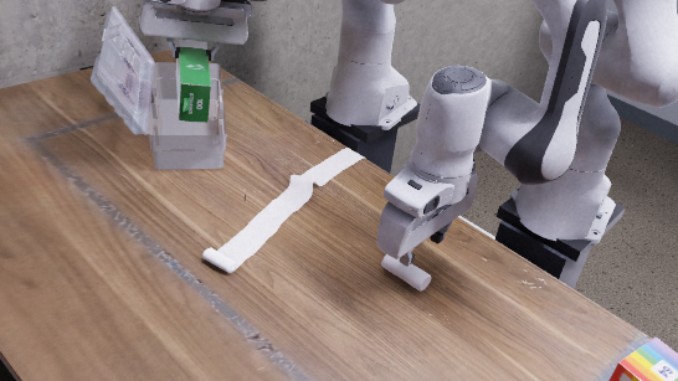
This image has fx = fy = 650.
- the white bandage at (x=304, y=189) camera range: 121 centimeters
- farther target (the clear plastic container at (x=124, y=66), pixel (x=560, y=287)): the clear plastic container at (x=124, y=66)
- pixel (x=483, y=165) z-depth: 300 centimeters
